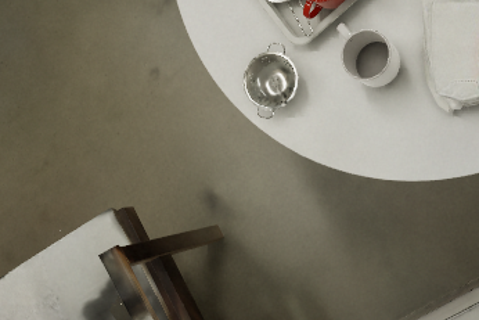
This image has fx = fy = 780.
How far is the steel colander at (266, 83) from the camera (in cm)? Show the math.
Physical size ≈ 10.1 cm
Edges: (249, 100), (291, 61)
Size in pixels = √((291 − 249)² + (100 − 61)²) = 57 px
Distance = focal length × physical size ÷ size in pixels = 780 × 10.1 ÷ 57 = 138.2 cm
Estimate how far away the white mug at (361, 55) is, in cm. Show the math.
Physical size ≈ 10.1 cm
Edges: (342, 52), (399, 63)
Size in pixels = √((399 − 342)² + (63 − 52)²) = 58 px
Distance = focal length × physical size ÷ size in pixels = 780 × 10.1 ÷ 58 = 135.8 cm
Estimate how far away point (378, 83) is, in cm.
131.1
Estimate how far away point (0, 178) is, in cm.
240.9
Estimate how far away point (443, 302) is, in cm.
201.0
